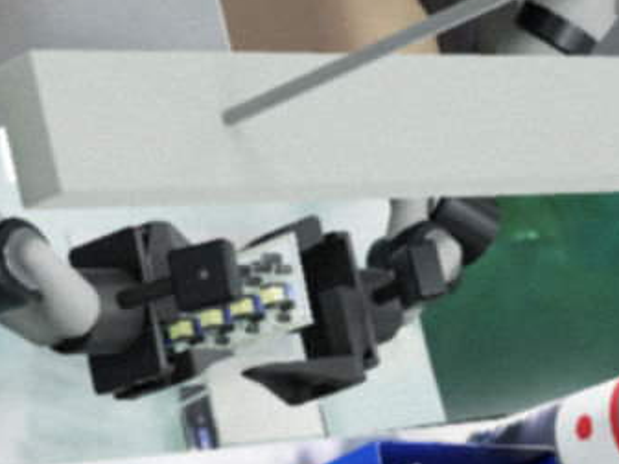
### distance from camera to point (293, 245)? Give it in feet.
8.3 feet

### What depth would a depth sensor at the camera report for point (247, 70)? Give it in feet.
6.1 feet

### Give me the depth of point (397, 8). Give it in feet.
11.2 feet

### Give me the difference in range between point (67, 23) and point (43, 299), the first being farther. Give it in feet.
3.1 feet

